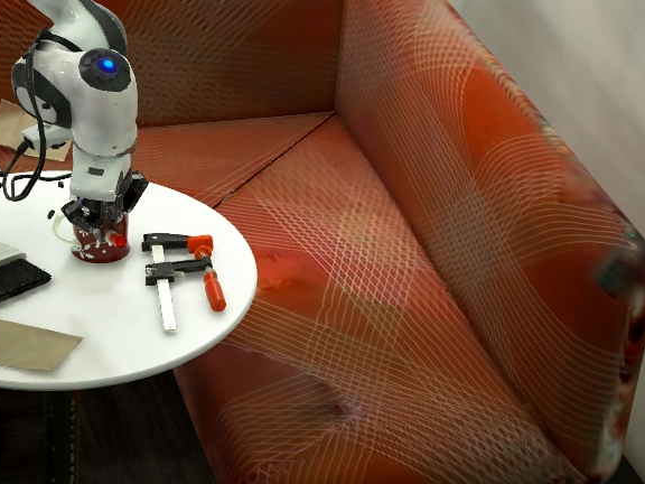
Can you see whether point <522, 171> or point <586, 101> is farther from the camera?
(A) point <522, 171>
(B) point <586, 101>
(B) point <586, 101>
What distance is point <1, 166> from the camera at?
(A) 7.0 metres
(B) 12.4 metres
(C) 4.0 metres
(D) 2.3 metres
(C) 4.0 metres
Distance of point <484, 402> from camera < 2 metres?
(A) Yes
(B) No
(B) No
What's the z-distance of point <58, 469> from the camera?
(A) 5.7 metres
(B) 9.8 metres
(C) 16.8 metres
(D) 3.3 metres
(D) 3.3 metres
